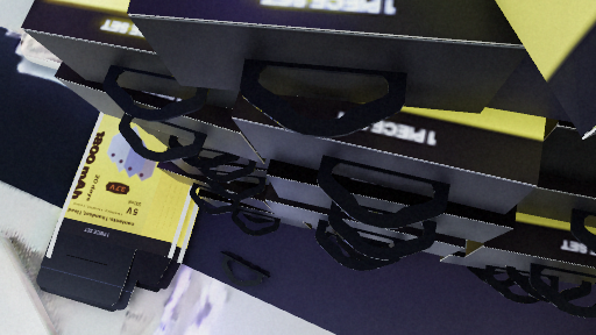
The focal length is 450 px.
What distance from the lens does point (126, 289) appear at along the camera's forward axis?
1.664 ft

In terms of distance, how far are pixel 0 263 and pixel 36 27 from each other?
1.457 ft

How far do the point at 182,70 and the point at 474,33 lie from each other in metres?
0.094

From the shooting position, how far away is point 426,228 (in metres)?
0.210

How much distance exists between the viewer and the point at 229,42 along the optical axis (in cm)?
13.2

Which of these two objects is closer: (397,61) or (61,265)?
(397,61)

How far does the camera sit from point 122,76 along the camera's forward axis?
8.60 inches

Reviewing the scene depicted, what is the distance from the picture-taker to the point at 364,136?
159 mm

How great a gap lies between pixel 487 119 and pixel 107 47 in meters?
0.155

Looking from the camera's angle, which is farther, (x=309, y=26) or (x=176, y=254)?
(x=176, y=254)

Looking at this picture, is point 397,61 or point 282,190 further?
point 282,190

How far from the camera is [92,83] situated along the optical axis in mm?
236

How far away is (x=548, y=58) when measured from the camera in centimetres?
10.3

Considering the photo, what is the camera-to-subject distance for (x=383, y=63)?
5.20 inches

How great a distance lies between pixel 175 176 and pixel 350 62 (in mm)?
328

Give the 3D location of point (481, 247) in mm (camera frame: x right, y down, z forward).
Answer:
(96, 42, 236)

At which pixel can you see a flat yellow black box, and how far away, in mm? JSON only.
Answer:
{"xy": [162, 284], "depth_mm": 507}

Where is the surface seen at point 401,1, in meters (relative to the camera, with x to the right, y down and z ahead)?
(0.027, -0.044, 0.120)
